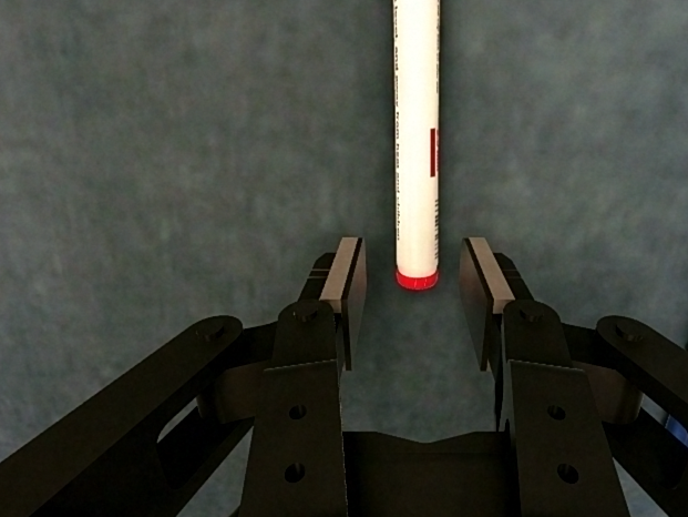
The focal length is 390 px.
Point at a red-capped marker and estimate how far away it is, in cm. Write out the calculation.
Position in the image: (412, 26)
Edge pixels: (395, 108), (438, 108)
Size in the image = 438 - 395 = 43 px
Real size ≈ 1.4 cm
Distance = focal length · real size / size in the image = 390 · 1.4 / 43 = 12.7 cm
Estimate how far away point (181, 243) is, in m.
0.153
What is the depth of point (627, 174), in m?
0.144
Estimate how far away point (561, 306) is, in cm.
15.8
